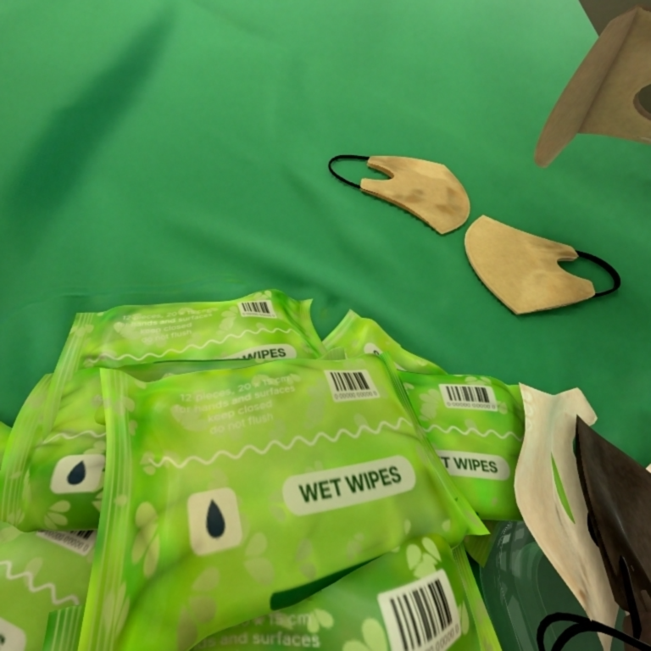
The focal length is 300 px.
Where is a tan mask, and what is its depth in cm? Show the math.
Location: (425, 199)
Edges: (360, 156), (469, 213)
Size in the image = sqrt((469 - 360)**2 + (213 - 156)**2) = 123 px
Physical size ~ 13.3 cm
Depth = focal length * physical size / size in the image = 300 * 13.3 / 123 = 32.4 cm
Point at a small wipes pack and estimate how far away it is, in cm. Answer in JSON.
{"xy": [101, 335], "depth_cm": 15.8}
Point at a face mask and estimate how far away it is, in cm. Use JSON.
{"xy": [545, 623], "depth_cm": 12.5}
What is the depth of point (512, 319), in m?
0.252
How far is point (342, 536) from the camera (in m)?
0.097
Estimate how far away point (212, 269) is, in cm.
23.2
